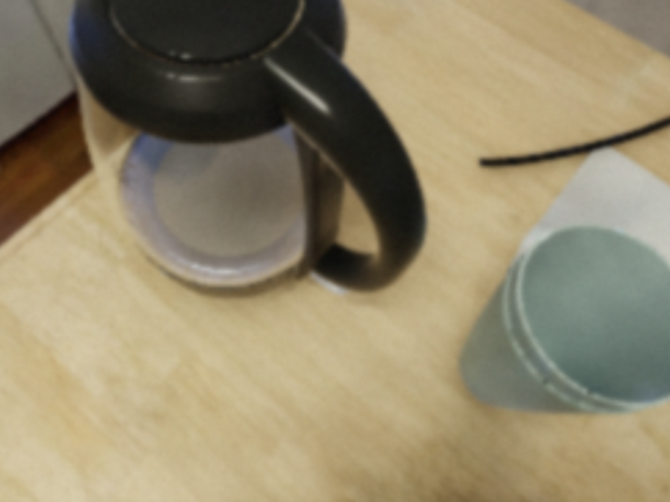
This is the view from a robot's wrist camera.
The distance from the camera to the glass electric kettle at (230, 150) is 22.9 cm.
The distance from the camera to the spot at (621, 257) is 30.1 cm.
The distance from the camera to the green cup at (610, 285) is 31.8 cm.
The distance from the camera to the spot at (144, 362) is 37.3 cm.
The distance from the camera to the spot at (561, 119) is 49.7 cm.
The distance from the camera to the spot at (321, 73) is 21.4 cm.
